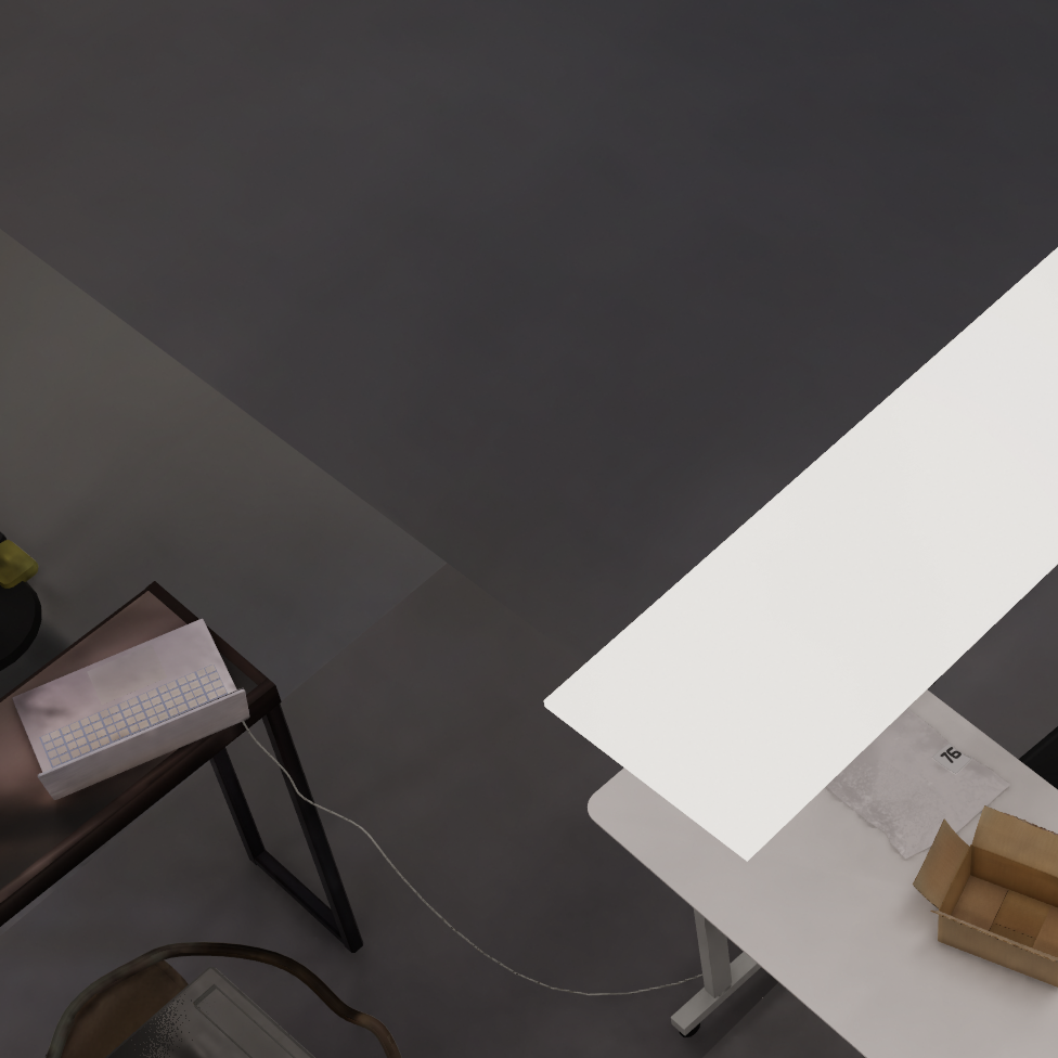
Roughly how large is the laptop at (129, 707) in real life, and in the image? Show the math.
True size ≈ 35.9 cm
Edges: (33, 749), (226, 667)
Apparent size = sqrt((226 - 33)^2 + (749 - 667)^2) = 210 px
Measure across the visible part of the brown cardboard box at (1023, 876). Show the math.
True size ≈ 23.9 cm
Edges: (989, 961), (1044, 828)
Apparent size = sqrt((1044 - 989)^2 + (961 - 828)^2) = 144 px
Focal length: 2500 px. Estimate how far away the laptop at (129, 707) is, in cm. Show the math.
Distance from the camera = focal length * true size / apparent size = 2500 * 35.9 / 210 = 427.4 cm
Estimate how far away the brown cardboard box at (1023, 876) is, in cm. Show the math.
Distance from the camera = focal length * true size / apparent size = 2500 * 23.9 / 144 = 414.9 cm
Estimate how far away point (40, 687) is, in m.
4.431
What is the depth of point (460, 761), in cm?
542.8
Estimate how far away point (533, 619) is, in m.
5.636
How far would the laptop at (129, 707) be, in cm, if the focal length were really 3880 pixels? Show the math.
Distance from the camera = focal length * true size / apparent size = 3880 * 35.9 / 210 = 663.3 cm
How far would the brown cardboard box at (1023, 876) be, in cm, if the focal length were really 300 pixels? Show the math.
Distance from the camera = focal length * true size / apparent size = 300 * 23.9 / 144 = 49.8 cm
